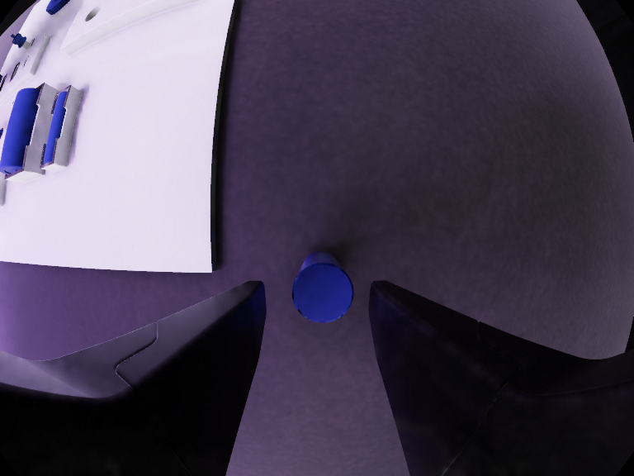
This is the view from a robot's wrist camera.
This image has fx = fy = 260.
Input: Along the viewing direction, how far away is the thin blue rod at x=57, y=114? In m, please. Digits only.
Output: 0.094
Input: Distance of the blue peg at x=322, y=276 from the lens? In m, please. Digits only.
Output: 0.066
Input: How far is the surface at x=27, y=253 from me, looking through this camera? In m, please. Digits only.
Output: 0.109
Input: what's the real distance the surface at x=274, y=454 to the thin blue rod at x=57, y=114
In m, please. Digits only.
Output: 0.249
